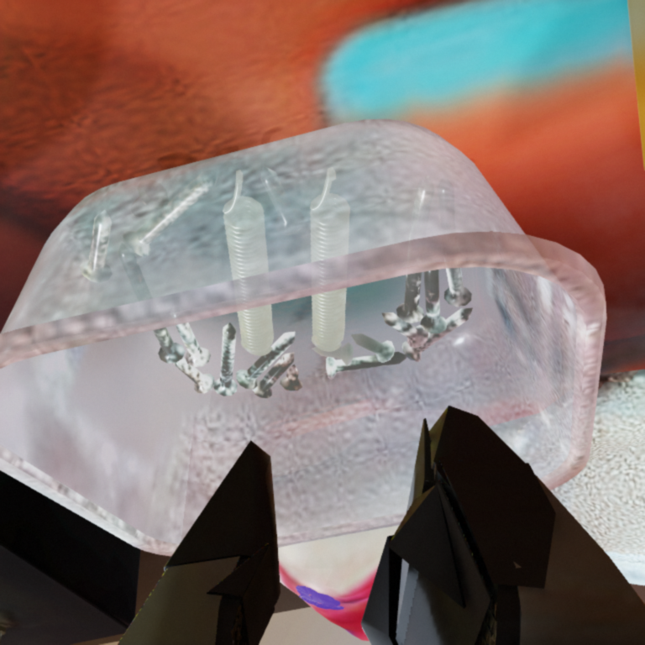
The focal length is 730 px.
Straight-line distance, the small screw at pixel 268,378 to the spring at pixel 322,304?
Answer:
~0.042 metres
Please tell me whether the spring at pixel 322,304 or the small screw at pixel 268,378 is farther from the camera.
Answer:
the small screw
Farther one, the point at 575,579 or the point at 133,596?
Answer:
the point at 133,596
